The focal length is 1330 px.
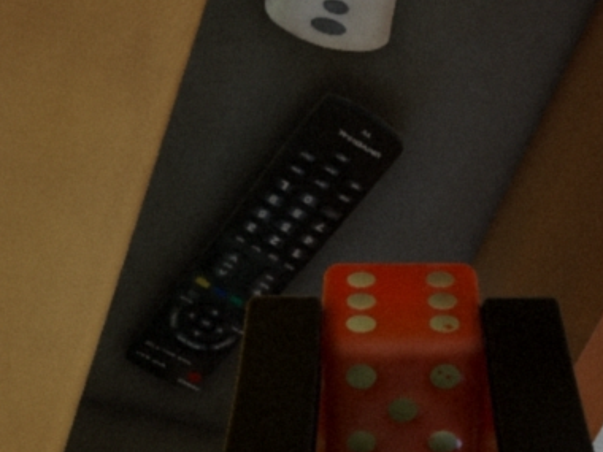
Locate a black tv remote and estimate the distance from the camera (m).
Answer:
[226, 276], 0.717 m

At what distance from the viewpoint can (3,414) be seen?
0.21m

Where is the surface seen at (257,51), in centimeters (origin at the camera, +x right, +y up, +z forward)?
(-2.2, 8.8, 67.2)

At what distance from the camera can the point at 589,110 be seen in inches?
24.69

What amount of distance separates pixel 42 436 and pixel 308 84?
48.7 centimetres

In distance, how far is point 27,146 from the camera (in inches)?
7.16

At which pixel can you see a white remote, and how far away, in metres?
(353, 8), 0.626 metres

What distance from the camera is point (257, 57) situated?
67.4cm

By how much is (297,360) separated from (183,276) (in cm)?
62.0

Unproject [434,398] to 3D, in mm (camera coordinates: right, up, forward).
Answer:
(12, -16, 122)

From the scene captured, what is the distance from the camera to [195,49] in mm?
672

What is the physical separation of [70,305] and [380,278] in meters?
0.08

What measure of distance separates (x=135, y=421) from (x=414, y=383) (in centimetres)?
68.4

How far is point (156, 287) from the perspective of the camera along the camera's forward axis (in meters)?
0.75

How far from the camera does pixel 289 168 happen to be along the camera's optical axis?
675 millimetres

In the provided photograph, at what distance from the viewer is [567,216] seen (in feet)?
2.02

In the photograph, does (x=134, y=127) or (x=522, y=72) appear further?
(x=522, y=72)
